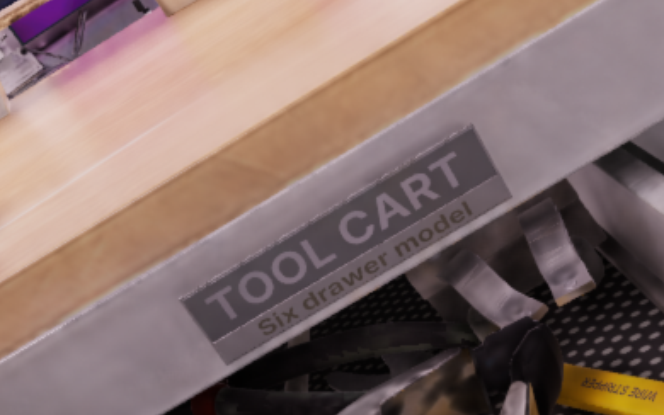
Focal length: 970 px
Tell me the distance between pixel [537, 0] and pixel [312, 300]. Measure in centimeters. -> 10 cm
depth from camera for pixel [58, 303]
Measure in centimeters. -> 26 cm
Please tell me the depth of pixel [537, 0] as seen from the camera. Measure in centimeters. -> 25 cm
Pixel [399, 70] from pixel [501, 332], distance (centimeters)? -> 8 cm
Depth of pixel [312, 300] from the viewer (centimeters)? -> 27 cm
Is the camera closer to pixel [210, 109] than to pixel [399, 70]? -> No
